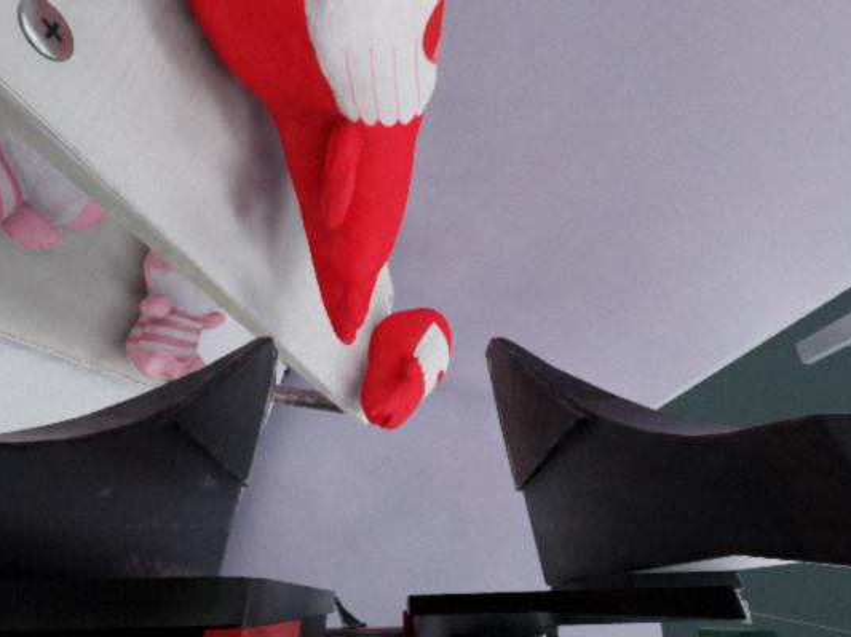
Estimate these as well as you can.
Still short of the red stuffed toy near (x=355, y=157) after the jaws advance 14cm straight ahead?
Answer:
No
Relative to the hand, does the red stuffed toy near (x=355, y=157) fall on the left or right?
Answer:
Left
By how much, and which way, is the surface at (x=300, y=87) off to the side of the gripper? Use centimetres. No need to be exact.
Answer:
Left by 3cm
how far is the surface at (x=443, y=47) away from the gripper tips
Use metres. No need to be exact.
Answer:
Roughly 0.32m
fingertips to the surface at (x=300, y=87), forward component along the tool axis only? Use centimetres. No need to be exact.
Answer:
Roughly 7cm
